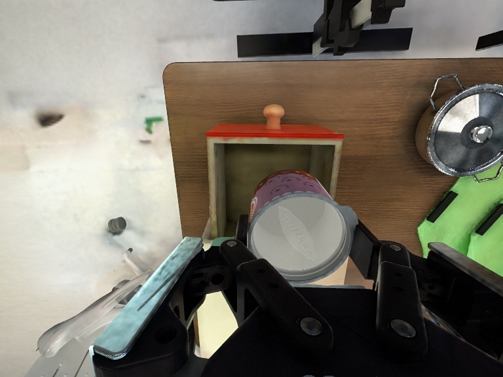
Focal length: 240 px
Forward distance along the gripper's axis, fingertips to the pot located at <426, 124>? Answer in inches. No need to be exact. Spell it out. Five inches
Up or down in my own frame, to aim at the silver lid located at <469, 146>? Up
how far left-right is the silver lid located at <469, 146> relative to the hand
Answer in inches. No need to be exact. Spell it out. Right: eight inches
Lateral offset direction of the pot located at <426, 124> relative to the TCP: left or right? Right
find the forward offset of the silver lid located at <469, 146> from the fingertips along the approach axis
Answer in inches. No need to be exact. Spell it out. Five inches
